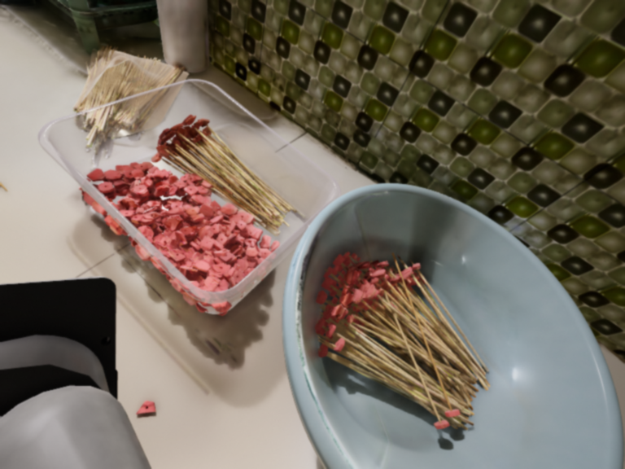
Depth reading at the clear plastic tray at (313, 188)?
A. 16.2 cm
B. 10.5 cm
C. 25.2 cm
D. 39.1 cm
D.
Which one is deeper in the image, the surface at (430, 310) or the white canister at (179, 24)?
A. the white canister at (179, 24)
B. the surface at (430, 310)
A.
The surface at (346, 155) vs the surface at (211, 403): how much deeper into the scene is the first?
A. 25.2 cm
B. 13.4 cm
A.
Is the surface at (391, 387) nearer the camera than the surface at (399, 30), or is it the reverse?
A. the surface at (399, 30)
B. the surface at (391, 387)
B.
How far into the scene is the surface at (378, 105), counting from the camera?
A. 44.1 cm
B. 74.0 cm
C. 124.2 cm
A.
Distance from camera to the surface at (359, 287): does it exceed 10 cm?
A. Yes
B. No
A.
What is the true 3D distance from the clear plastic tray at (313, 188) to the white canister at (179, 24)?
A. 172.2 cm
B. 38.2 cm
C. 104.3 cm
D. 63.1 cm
B.
